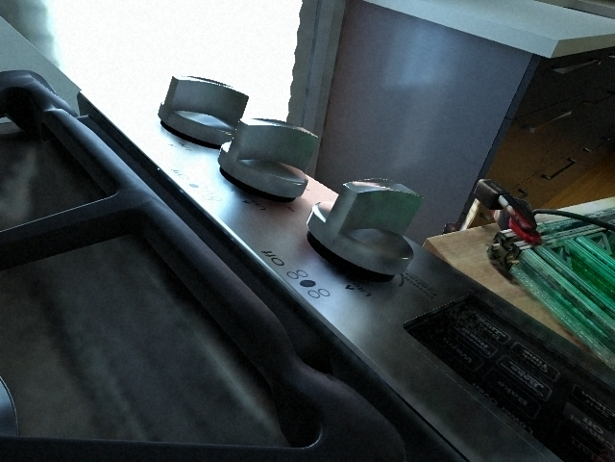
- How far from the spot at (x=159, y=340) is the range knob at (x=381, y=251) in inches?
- Looks like 3.8 in.
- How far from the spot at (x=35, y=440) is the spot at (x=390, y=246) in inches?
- Looks like 5.3 in.
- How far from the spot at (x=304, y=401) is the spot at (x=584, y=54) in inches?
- Looks like 56.5 in.
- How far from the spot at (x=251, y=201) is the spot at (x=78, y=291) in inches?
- Looks like 3.7 in.
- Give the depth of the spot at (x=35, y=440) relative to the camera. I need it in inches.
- About 3.4 in from the camera.
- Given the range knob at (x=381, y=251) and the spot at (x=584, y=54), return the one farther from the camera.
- The spot at (x=584, y=54) is further.
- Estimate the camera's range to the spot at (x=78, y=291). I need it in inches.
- 7.9 in or so.
